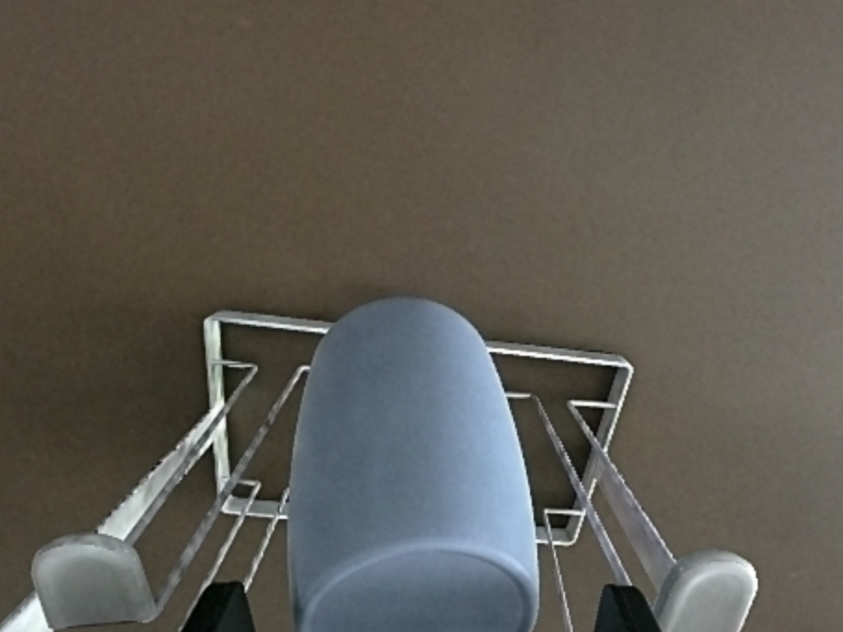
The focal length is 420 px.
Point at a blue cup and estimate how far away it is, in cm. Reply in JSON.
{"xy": [399, 590], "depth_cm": 8.4}
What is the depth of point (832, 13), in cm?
18.1
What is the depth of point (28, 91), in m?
0.190
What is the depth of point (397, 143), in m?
0.199
